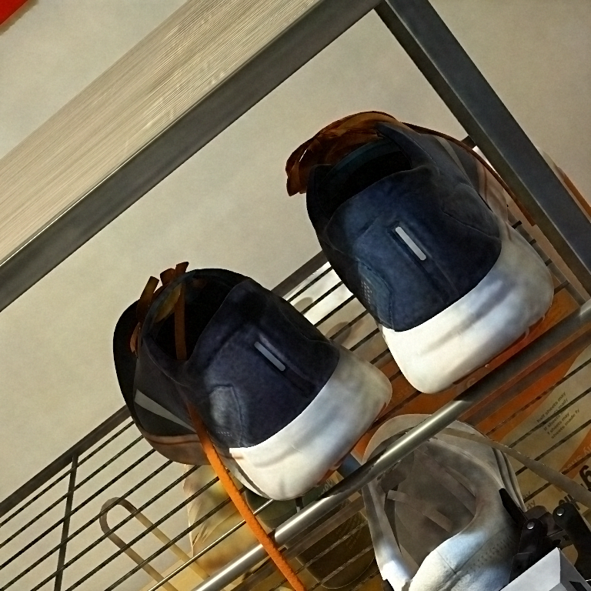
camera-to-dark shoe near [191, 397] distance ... 62.8 centimeters
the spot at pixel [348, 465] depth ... 131.7 centimeters
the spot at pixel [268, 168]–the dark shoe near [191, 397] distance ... 78.2 centimeters
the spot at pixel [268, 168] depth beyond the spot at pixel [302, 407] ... 78.7 centimeters
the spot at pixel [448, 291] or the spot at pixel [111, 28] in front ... the spot at pixel [448, 291]
